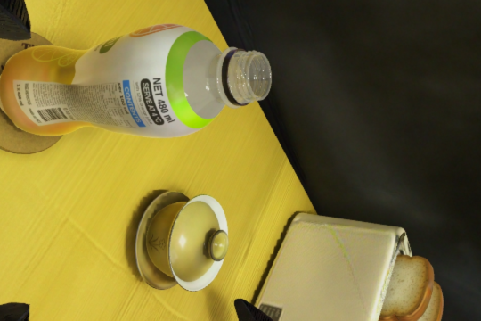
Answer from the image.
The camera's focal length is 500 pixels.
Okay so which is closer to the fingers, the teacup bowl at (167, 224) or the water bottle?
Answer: the water bottle
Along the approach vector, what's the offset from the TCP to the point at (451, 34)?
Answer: 12.5 inches
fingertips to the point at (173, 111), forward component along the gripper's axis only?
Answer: 3.1 inches
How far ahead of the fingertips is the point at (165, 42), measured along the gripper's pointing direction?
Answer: 3.0 inches
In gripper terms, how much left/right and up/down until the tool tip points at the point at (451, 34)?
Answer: right 9.9 inches; up 4.9 inches
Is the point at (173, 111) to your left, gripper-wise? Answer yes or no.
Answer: no
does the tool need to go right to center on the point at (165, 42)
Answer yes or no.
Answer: yes
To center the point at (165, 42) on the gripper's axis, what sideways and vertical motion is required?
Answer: right 1.2 inches; up 2.7 inches
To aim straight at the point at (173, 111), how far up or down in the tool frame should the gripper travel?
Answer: up 1.2 inches
